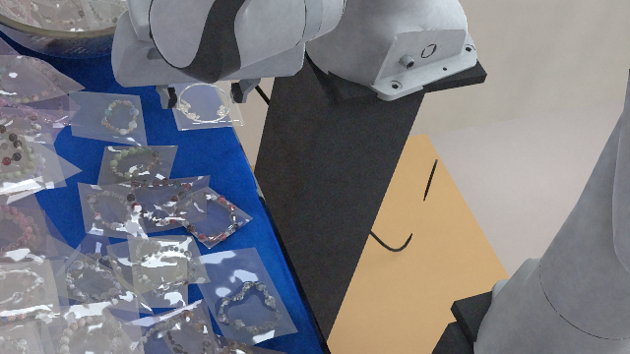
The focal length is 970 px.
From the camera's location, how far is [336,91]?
46.13 inches

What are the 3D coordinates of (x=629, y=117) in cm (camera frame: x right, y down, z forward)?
(21.7, -4.1, 67.3)

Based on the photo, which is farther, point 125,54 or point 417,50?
point 417,50

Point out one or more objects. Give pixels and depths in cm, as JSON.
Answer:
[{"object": "bagged bead bracelet", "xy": [148, 267], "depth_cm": 95.3}, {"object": "bagged dark red bracelet", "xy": [144, 212], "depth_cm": 99.0}]

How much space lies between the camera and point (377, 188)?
54.21 inches

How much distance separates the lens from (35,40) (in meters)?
1.074

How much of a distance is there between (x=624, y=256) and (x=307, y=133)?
631mm

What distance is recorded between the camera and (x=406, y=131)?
129.0 cm

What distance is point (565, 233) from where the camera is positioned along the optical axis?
82.6 cm

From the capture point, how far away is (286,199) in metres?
1.368

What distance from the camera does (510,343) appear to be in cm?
91.9

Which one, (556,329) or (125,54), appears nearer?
(556,329)

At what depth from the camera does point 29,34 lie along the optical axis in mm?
1063

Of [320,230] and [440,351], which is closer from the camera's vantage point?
[440,351]

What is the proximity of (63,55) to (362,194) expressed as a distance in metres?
0.473

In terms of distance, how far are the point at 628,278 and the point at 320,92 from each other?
1.675ft

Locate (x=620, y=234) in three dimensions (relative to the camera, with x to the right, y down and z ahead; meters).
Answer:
(0.210, 0.039, 0.667)

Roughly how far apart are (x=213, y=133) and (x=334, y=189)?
28.1 cm
